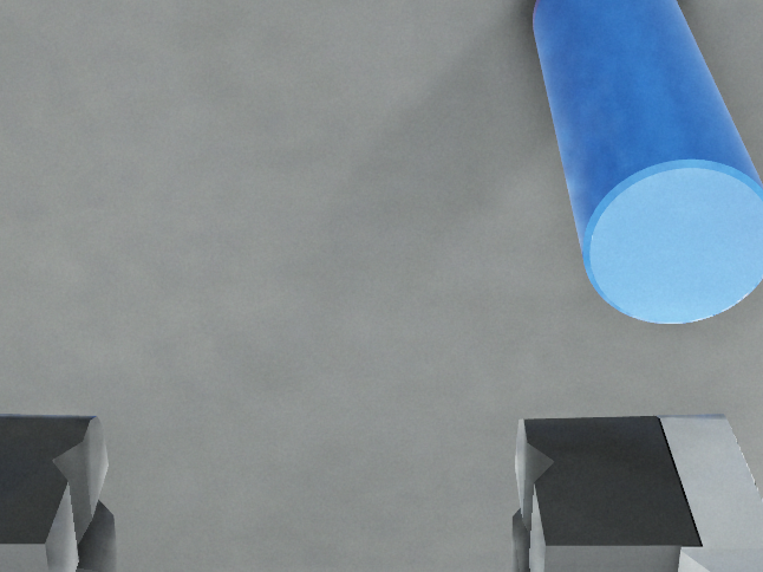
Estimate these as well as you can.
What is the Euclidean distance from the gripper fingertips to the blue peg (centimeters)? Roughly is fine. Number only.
4
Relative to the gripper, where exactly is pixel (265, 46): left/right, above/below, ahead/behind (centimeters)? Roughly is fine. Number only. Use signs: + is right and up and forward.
-1, 1, 7
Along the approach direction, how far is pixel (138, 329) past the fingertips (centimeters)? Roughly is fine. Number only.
7
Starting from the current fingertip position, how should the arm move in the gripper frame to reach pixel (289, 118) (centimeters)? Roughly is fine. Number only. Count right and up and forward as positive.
-1, 0, 7
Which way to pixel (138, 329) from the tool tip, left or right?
left
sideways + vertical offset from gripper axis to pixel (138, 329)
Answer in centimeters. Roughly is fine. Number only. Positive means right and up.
-3, -3
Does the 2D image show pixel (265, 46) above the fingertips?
yes
